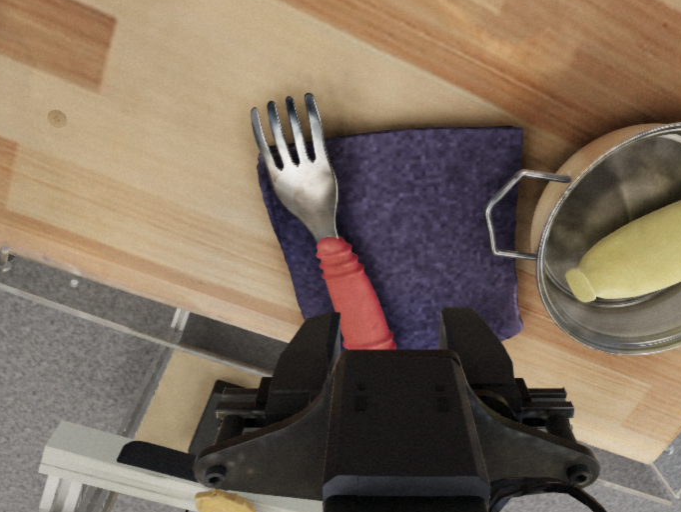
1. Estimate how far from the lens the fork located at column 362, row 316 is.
24.1 cm
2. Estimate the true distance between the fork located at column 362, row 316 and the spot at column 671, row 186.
14.6 cm
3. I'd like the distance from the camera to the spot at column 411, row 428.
10.3 cm
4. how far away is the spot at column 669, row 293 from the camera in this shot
25.4 cm
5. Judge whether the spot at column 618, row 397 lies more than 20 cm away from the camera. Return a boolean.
true
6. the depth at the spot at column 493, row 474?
13.8 cm
